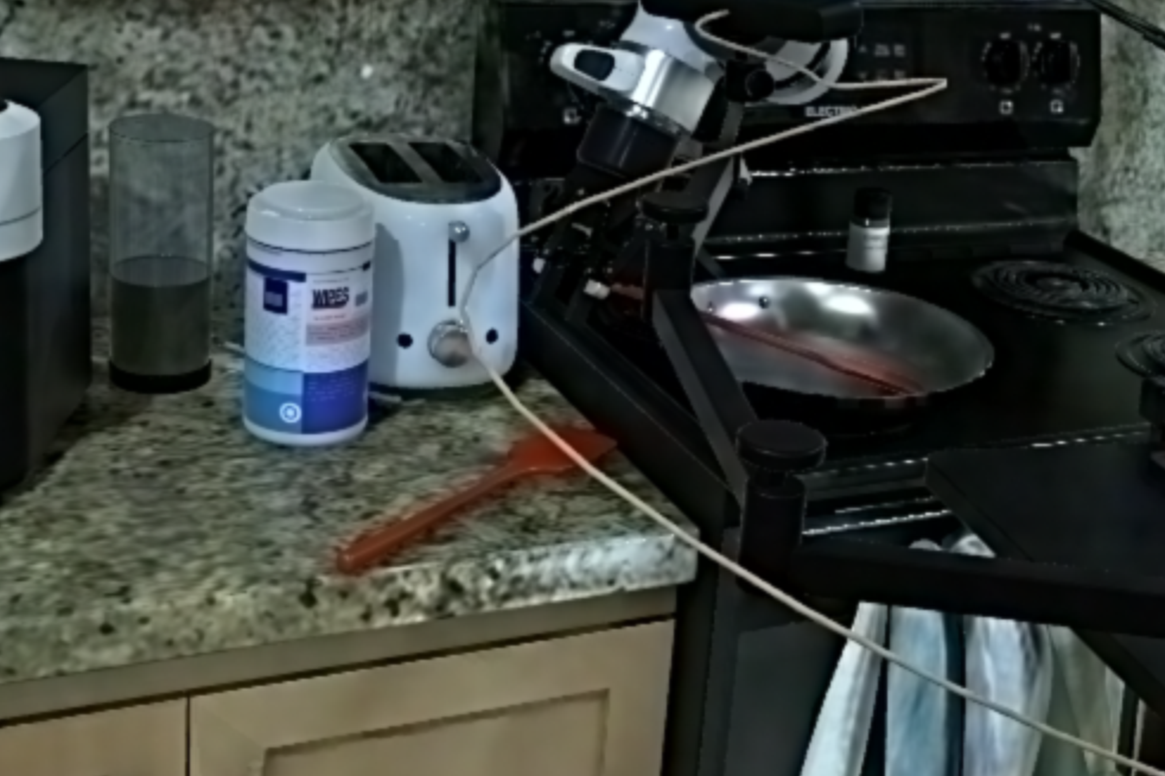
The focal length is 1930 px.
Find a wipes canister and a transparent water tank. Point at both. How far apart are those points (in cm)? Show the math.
Wipes canister: pixel (302, 255), depth: about 159.5 cm
Transparent water tank: pixel (157, 224), depth: about 167.8 cm
Gap in the image plane: about 15.0 cm
Depth gap = 167.8 - 159.5 = 8.3 cm
Straight-line distance = sqrt(gap in the image plane^2 + depth gap^2) = sqrt(15.0^2 + 8.3^2) = 17.1 cm
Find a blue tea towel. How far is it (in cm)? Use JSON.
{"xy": [924, 741], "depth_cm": 156.8}
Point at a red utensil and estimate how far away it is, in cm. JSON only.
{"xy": [364, 551], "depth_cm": 145.0}
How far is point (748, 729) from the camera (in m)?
1.610
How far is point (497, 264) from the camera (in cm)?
176.1
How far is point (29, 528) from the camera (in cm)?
146.1
